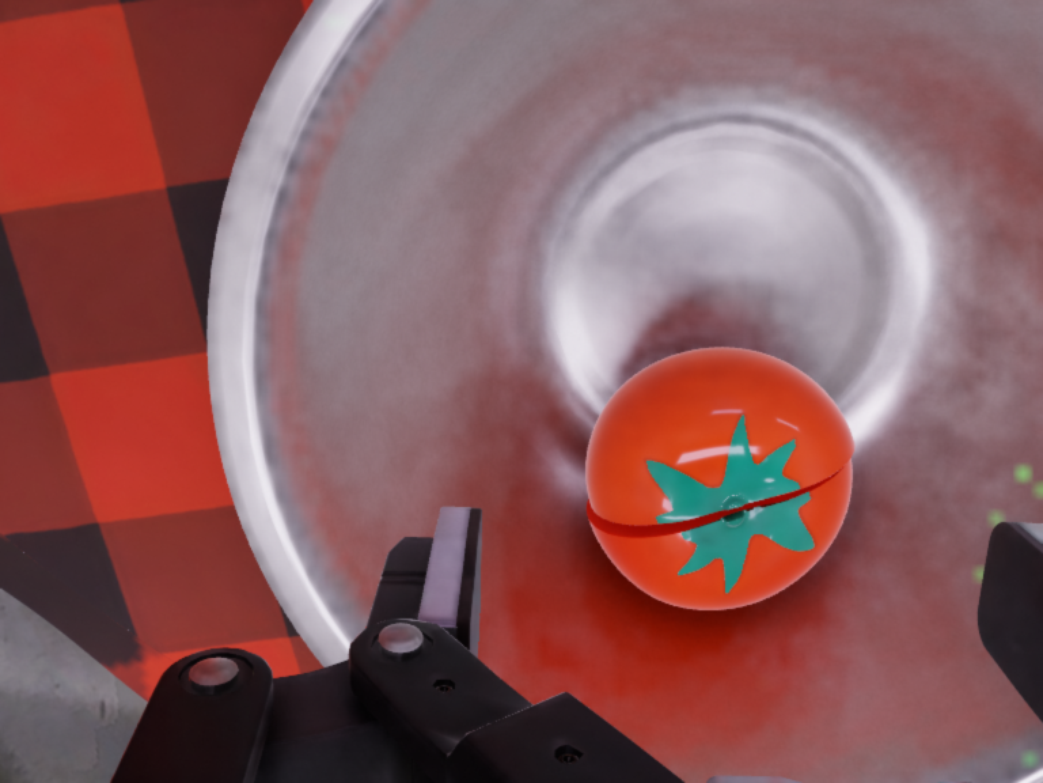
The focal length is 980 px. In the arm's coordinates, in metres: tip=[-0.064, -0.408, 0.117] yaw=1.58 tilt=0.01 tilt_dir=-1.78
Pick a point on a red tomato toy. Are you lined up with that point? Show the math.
Red tomato toy: pixel (636, 461)
Where the gripper would land: (688, 466)
Error right in the picture ≈ -0.010 m
Error up in the picture ≈ -0.001 m
Picture right, in the arm's axes = (cos(yaw), sin(yaw)) = (cos(1.58), sin(1.58)) = (-0.009, 1.000)
Picture up, in the arm's axes = (-sin(yaw), cos(yaw)) = (-1.000, -0.009)
Move = error right * picture right + error up * picture up = -0.010 * (-0.009, 1.000) + (-0.001) * (-1.000, -0.009) = (0.001, -0.010) m
New position = tip + move = (-0.064, -0.408) + (0.001, -0.010) = (-0.063, -0.418) m
Distance to move = sqrt(0.001^2 + (-0.010)^2) = 0.010 m
Lined up (within 0.02 m)? 0.010 < 0.02, so yes
